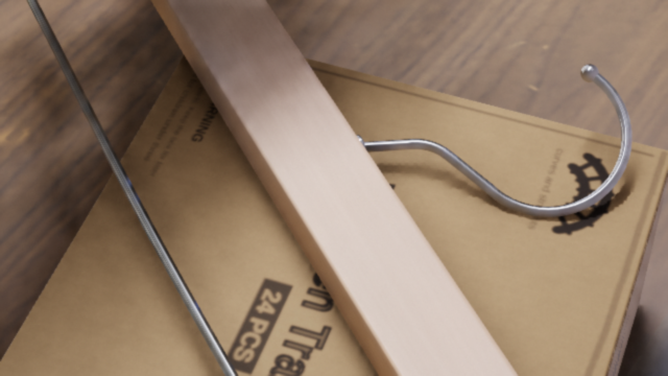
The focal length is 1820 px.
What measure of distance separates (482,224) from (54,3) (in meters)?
0.228

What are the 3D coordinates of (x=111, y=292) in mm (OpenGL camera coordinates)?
(-59, -28, -481)

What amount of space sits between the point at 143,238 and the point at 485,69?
7.56 inches

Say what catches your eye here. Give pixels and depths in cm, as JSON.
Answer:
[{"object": "wooden hanger", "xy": [317, 209], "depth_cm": 48.6}]

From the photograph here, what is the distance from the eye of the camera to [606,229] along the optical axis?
502mm

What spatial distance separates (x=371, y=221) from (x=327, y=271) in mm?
19

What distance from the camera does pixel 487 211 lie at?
1.657 ft

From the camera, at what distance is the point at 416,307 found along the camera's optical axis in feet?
1.521

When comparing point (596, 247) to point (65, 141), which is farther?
point (65, 141)

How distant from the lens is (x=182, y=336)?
1.547ft

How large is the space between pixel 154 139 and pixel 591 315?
0.135 meters

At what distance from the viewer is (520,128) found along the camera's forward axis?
52.8 centimetres

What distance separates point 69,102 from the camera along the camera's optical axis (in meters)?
0.627

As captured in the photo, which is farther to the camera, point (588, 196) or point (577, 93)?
point (577, 93)

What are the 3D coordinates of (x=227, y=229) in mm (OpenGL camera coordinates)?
(-29, -11, -498)

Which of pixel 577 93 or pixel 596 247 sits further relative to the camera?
pixel 577 93

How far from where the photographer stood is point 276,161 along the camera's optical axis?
49.8 cm

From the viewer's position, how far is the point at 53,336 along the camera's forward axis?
1.543 ft
